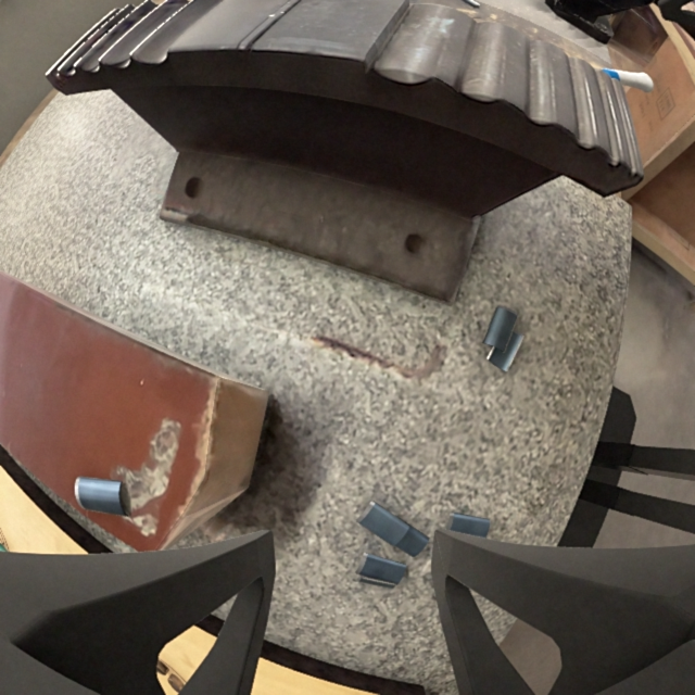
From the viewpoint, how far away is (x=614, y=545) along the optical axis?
1.015 meters

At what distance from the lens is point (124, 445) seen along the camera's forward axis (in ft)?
0.344

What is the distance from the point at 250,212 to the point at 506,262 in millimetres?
149

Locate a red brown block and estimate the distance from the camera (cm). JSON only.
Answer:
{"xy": [130, 426], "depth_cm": 10.6}

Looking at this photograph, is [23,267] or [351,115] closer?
[351,115]

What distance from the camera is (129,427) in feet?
0.348

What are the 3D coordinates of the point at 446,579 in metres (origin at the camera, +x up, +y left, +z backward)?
(-0.055, -0.024, -0.068)

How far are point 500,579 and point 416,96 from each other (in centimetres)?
11.7

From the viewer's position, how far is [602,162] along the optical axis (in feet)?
0.243

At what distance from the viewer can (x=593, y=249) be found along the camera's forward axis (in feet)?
0.614

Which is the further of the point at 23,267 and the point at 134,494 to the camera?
the point at 23,267

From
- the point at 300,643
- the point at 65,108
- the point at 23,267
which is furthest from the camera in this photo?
the point at 65,108

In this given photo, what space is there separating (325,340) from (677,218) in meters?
1.637

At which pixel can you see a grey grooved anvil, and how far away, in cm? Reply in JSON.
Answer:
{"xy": [371, 153], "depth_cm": 14.3}

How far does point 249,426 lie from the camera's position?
148 mm

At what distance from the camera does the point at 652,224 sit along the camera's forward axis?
0.994m

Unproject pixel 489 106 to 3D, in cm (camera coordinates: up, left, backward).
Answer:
(6.7, -4.0, -7.6)

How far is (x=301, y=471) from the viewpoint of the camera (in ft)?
0.546

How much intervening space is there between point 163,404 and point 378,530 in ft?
0.376
